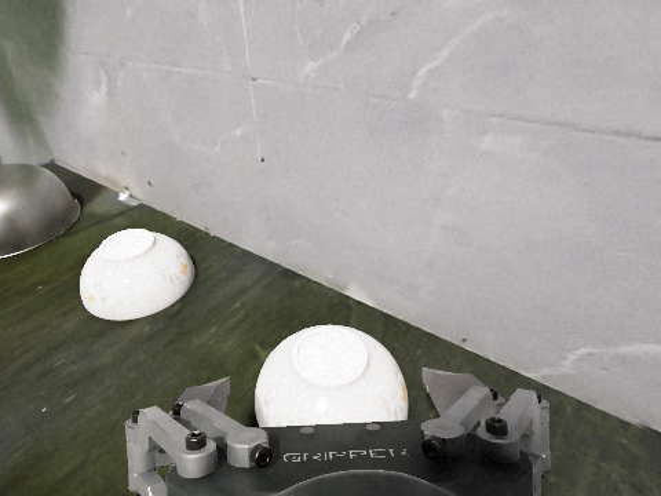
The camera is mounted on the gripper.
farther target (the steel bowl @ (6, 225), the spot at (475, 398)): the steel bowl @ (6, 225)
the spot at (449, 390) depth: 178 millimeters
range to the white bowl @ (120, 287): 298 millimeters
